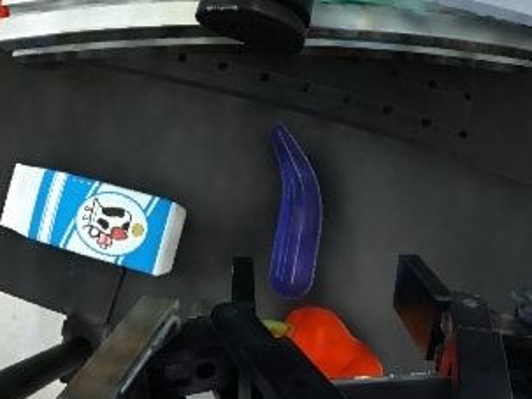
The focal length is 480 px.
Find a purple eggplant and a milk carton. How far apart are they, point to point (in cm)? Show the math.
Purple eggplant: pixel (301, 264), depth ≈ 25.0 cm
Milk carton: pixel (51, 211), depth ≈ 24.3 cm
Difference in the image plane ≈ 13.6 cm
Depth difference = 25.0 - 24.3 = 0.7 cm
Distance = sqrt(difference in the image plane^2 + depth difference^2) = sqrt(13.6^2 + 0.7^2) = 13.6 cm
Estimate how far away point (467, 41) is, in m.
0.23
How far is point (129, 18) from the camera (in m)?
0.24
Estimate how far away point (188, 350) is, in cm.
11.7
